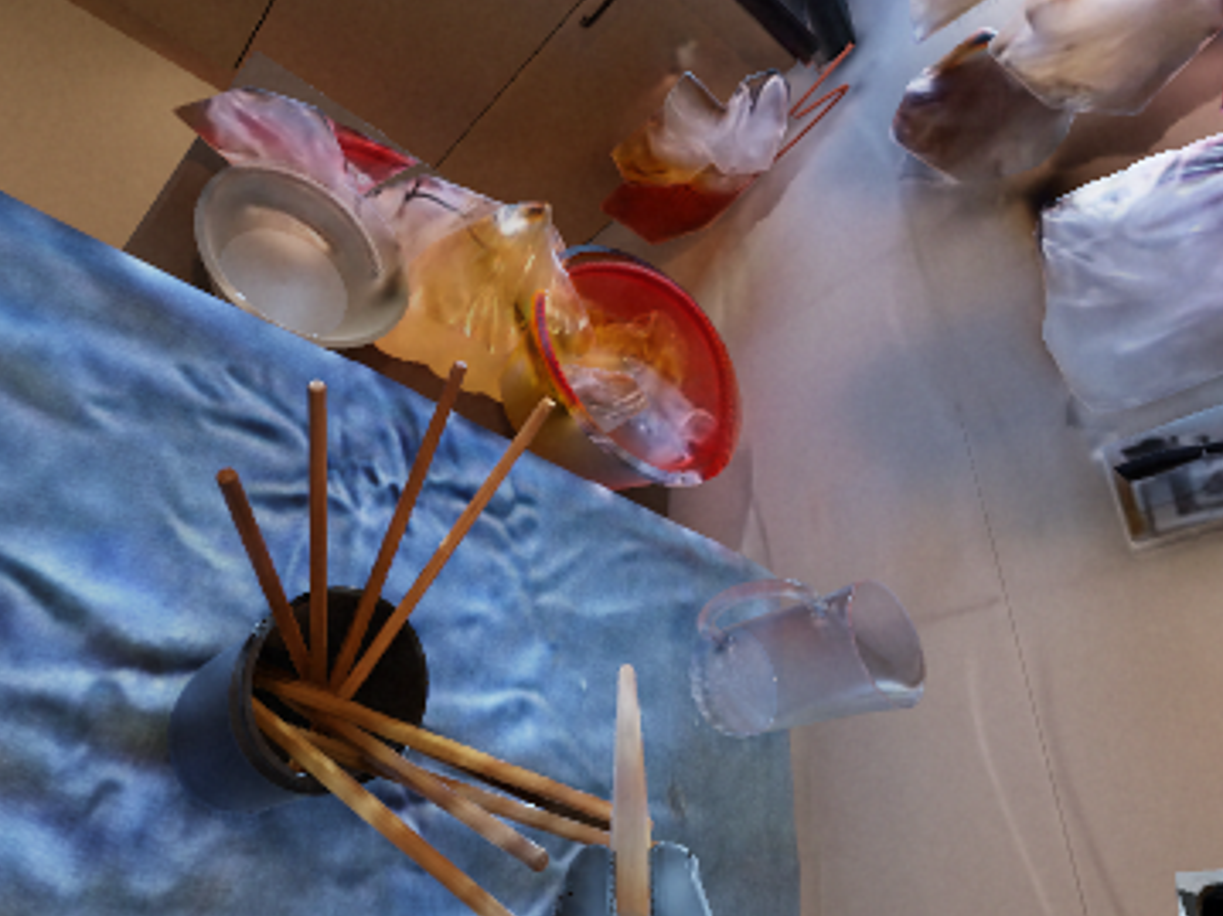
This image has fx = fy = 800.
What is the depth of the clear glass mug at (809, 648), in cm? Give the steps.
Actual size ≈ 16.9 cm
Opposite edges: (688, 670), (915, 629)
Size in pixels = √((915 - 688)² + (670 - 629)²) = 231 px
Depth = focal length · actual size / size in pixels = 800 · 16.9 / 231 = 58.5 cm
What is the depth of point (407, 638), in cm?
36.3
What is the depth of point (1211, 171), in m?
0.55
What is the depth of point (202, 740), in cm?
33.5
